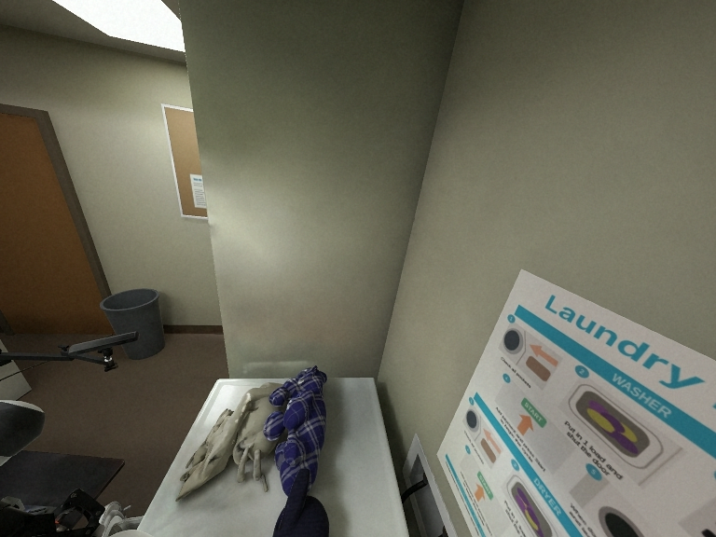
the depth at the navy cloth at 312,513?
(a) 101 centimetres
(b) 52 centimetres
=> (b)
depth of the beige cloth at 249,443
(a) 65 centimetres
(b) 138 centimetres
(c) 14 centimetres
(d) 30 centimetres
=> (a)
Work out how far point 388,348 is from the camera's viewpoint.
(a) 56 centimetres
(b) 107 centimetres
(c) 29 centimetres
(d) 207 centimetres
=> (b)
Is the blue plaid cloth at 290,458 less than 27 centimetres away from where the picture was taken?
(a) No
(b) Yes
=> (a)
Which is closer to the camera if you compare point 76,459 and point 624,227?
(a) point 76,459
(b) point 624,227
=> (b)
